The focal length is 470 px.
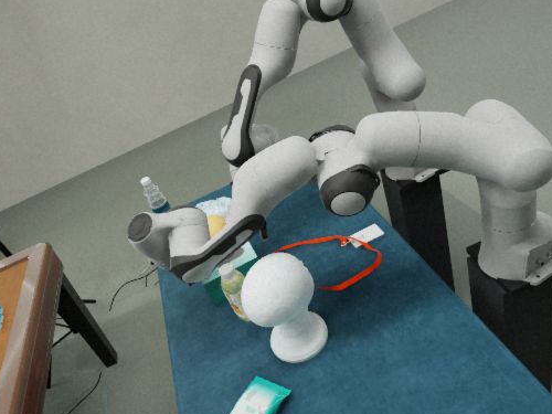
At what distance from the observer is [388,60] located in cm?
123.5

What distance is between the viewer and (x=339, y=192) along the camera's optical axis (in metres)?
0.88

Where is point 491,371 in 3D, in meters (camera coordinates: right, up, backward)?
(0.433, -0.330, -0.935)

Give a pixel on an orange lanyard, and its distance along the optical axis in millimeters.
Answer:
(369, 269), 1242 millimeters

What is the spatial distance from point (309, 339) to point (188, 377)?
325 mm

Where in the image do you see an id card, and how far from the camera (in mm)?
(374,231), 1353 mm

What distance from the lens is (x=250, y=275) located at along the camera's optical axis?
39.58 inches

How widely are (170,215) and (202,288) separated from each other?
0.41 metres

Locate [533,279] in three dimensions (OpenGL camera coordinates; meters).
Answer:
(0.577, -0.163, -1.044)

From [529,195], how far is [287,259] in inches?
20.36

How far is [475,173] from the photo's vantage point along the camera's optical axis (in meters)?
0.90

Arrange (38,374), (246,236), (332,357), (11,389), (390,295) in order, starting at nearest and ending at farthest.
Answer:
(246,236) → (332,357) → (390,295) → (11,389) → (38,374)

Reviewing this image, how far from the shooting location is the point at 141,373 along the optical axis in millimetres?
2173

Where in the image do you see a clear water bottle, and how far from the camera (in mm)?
(152, 190), 1584 mm

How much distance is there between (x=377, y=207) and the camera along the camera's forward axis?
8.444ft

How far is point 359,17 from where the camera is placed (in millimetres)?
1176

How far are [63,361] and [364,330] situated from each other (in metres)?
1.91

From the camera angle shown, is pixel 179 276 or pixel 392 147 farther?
pixel 179 276

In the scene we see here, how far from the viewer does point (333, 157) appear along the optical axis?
0.92m

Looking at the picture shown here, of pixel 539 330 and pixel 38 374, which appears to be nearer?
pixel 539 330
